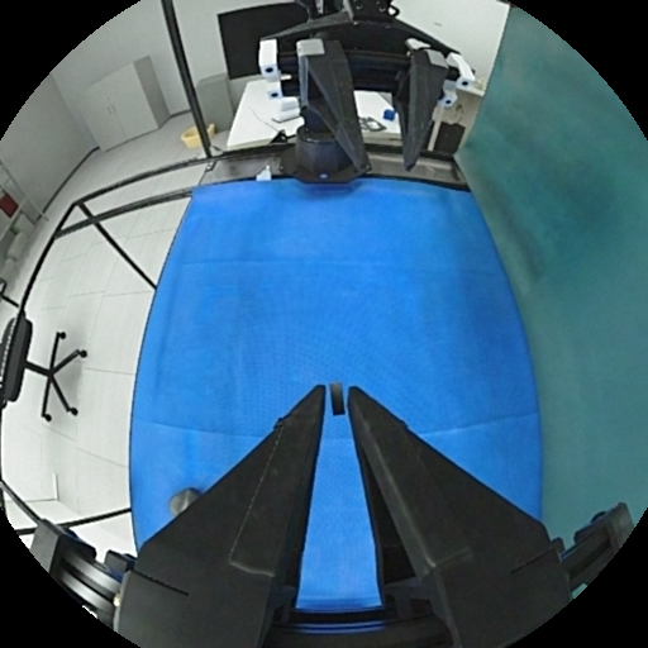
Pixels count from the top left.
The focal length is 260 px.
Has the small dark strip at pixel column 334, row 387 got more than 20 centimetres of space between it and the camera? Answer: No.
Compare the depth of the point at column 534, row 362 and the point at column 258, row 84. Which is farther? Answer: The point at column 258, row 84 is farther.
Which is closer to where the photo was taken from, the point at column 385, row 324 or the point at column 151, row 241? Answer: The point at column 385, row 324, by the look of it.
